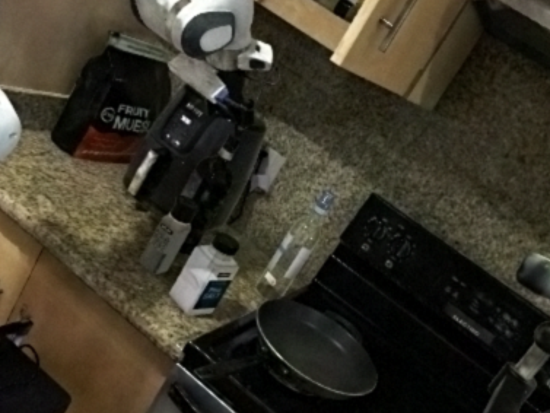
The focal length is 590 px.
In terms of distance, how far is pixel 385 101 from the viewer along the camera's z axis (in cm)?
153.3

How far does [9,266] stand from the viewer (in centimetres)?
133.6

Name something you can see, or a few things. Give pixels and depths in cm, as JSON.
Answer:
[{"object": "black bag", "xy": [110, 110], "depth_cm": 159.5}, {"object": "black frying pan", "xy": [305, 355], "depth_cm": 117.6}]

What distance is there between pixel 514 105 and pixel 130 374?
3.478 ft

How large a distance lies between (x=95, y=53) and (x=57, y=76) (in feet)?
0.401

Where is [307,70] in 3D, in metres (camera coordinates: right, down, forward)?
(0.096, -0.369, 1.623)

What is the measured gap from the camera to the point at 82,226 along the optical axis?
132.4cm

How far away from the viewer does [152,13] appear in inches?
42.38

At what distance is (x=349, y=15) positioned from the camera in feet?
4.729

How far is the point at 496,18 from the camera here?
1309 mm

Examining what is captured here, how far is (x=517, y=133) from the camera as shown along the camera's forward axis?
1395mm

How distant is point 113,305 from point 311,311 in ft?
1.329

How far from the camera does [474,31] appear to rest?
134.7cm

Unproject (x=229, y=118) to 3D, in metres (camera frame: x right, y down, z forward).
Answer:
(-0.101, -0.213, 1.473)
